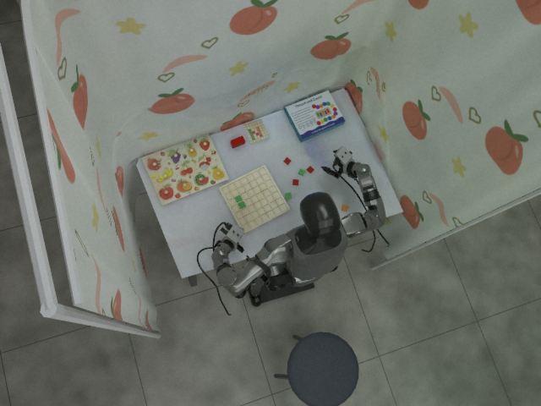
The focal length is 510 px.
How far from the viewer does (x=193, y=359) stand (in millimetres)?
2594

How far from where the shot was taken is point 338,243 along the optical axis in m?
1.71

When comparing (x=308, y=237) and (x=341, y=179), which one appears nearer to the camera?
(x=308, y=237)

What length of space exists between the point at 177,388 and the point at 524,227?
84.85 inches

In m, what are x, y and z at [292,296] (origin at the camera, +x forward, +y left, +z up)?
(2.742, -0.120, -0.498)

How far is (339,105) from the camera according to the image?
225.1cm

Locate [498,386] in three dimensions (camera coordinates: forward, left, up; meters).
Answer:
(2.749, -1.219, -0.984)

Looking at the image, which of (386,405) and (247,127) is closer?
(247,127)

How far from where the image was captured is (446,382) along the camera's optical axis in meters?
2.72

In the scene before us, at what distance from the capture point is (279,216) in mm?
2081

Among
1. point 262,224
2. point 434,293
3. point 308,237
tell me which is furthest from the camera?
point 434,293

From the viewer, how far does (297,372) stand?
2206mm

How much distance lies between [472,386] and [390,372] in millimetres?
454

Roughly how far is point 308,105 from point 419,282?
1.27 m

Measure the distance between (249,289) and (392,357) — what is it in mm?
841

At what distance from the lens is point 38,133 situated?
9.208 feet

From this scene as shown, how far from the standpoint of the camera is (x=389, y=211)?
2147 mm
